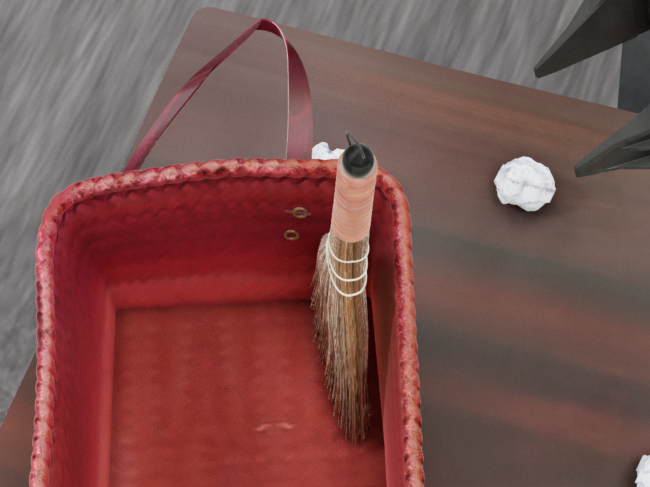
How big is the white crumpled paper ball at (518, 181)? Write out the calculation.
True span: about 4.6 cm
Edges: (498, 171), (551, 198)
Span in pixels = sqrt((551 - 498)^2 + (198 - 171)^2) = 59 px
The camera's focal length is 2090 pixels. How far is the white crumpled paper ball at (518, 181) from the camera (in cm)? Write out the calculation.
Depth = focal length * true span / span in pixels = 2090 * 4.6 / 59 = 162.9 cm
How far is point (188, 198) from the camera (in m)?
1.512
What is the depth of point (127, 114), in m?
2.586
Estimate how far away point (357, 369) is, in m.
1.487
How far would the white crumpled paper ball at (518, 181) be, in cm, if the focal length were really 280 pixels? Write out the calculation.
Depth = focal length * true span / span in pixels = 280 * 4.6 / 59 = 21.8 cm
